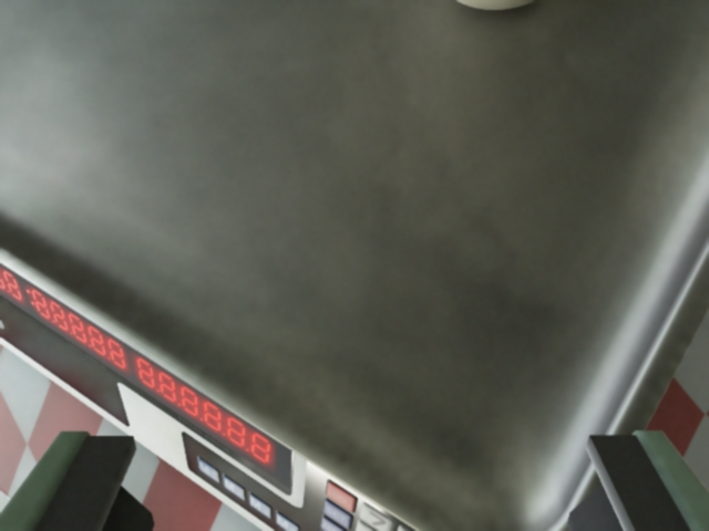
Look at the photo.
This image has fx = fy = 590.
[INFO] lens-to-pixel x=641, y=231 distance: 16 cm.
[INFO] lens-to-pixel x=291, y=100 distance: 20 cm.
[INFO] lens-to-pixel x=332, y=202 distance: 19 cm.
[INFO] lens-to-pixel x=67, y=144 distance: 23 cm.
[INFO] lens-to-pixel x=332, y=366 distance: 19 cm.
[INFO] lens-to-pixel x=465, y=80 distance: 18 cm.
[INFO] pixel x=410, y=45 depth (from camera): 18 cm.
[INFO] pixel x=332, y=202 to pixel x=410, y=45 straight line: 5 cm.
